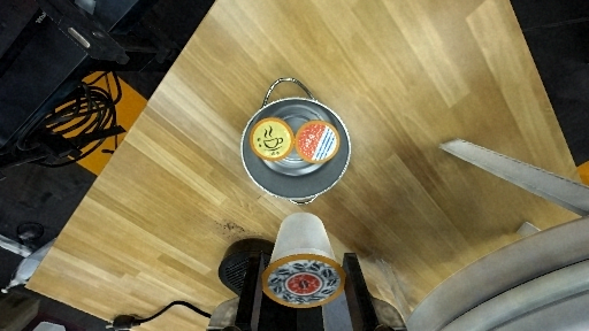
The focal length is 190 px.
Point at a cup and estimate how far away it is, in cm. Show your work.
Pixel: (280, 138)
Endpoints: (249, 139), (294, 139)
Size in the image = 294 − 249 = 45 px
True size ≈ 5.0 cm
Distance from the camera = focal length × true size / size in the image = 190 × 5.0 / 45 = 21.1 cm
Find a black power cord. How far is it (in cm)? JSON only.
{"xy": [129, 321], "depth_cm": 44.2}
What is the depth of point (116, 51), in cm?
19.1
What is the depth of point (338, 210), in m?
0.318
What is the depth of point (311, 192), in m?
0.244
